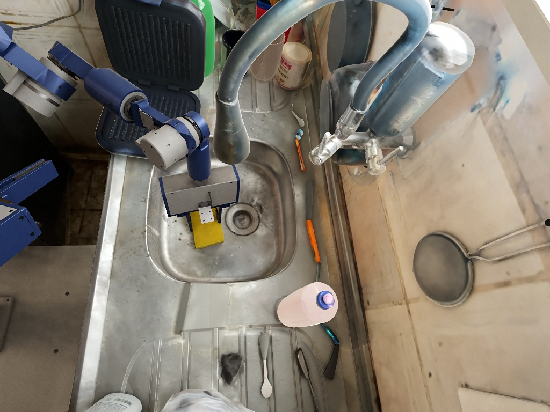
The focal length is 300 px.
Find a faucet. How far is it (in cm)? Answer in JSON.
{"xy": [431, 42], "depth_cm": 30.3}
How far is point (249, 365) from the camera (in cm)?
56.9
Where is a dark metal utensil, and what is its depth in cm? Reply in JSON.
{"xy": [304, 363], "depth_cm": 58.1}
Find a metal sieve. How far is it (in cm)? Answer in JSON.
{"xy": [435, 265], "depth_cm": 38.8}
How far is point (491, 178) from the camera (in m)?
0.333
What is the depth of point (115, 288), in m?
0.572
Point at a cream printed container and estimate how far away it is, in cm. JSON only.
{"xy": [302, 54], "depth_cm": 79.9}
